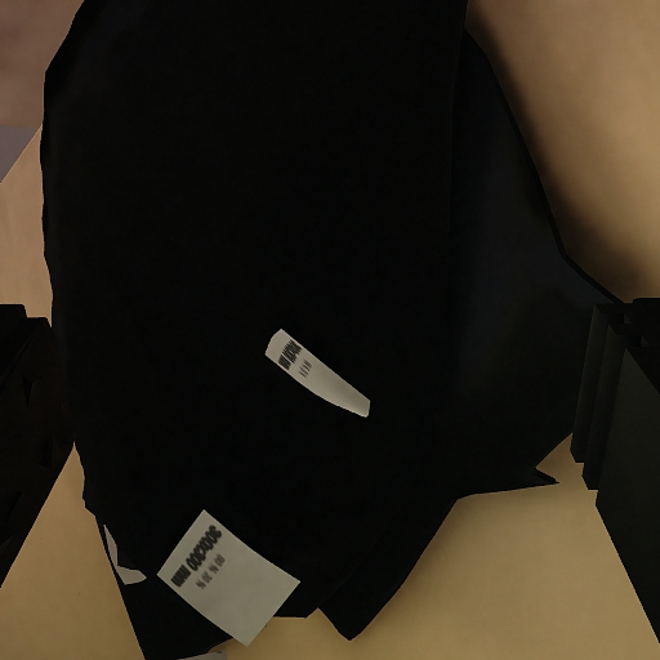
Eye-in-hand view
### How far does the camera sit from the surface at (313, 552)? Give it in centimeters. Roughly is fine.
25 centimeters

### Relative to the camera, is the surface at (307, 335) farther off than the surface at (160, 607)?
no

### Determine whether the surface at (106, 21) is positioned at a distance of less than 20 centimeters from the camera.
no

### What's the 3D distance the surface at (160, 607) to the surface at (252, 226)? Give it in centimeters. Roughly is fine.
25 centimeters

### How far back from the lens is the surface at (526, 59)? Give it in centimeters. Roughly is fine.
24 centimeters

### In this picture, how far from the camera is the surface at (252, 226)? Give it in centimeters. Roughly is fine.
24 centimeters

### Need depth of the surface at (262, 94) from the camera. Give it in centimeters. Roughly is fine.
23 centimeters

